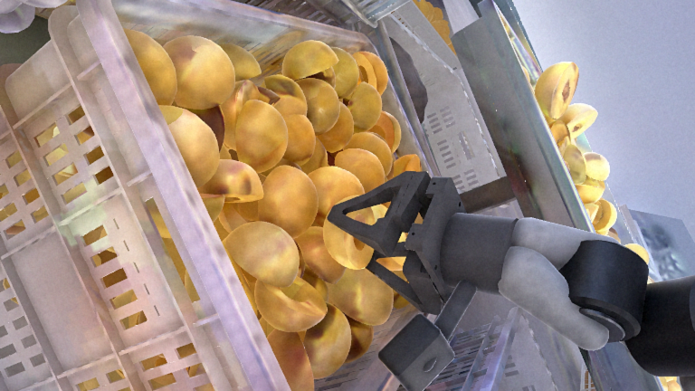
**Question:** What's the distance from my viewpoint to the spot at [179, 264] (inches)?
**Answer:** 15.3

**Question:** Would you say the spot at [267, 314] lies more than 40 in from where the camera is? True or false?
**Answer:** False

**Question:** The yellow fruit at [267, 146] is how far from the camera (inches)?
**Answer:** 17.3

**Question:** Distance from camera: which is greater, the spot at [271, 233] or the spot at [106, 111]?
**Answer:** spot at [271, 233]

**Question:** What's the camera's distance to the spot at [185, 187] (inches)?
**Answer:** 12.7

